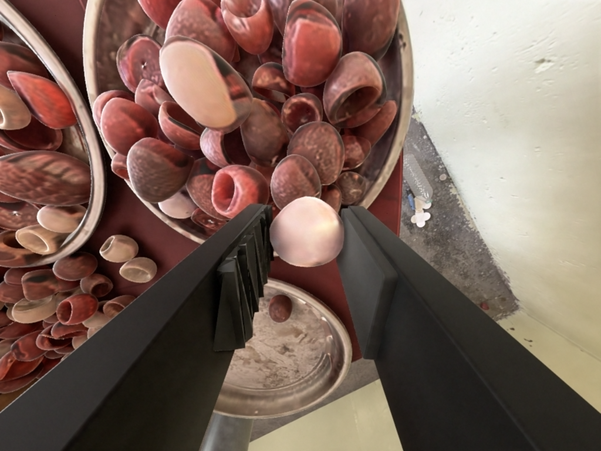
Of pixel column 114, row 56 and pixel column 275, row 390, the more distant from the viewpoint is pixel column 275, row 390.
The camera sees pixel column 303, row 233 at a depth of 6.4 centimeters.
Between pixel column 301, row 280 and pixel column 284, row 179, the object deeper in the scene is pixel column 301, row 280.
Depth-wise, of pixel column 247, row 314 and pixel column 156, row 194, the nearer is pixel column 247, row 314.
A straight line from pixel column 114, row 56 to pixel column 247, row 314 would be 23.2 centimeters long.
distance from pixel column 275, row 390 to pixel column 156, row 194 is roughly 34.6 centimeters
Pixel column 284, row 179 and pixel column 301, row 280 sit about 15.8 centimeters from each other.
